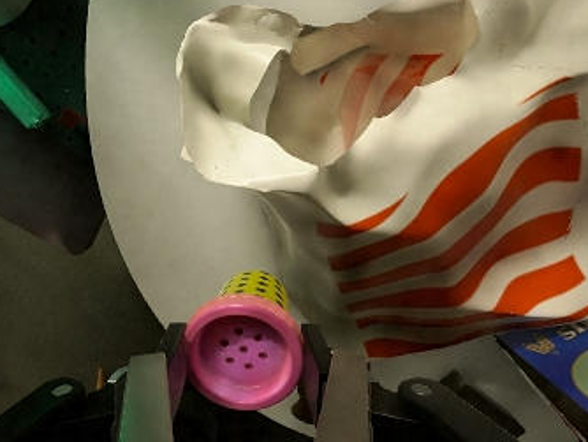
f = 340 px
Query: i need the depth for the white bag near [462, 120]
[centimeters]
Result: approx. 27.4 centimeters
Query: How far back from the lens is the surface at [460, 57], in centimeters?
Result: approx. 36.8 centimeters
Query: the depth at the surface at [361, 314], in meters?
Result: approx. 0.388 meters
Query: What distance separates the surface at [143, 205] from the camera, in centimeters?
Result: approx. 37.5 centimeters
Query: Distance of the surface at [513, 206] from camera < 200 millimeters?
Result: no
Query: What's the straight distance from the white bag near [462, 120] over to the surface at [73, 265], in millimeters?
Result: approx. 1653 millimeters
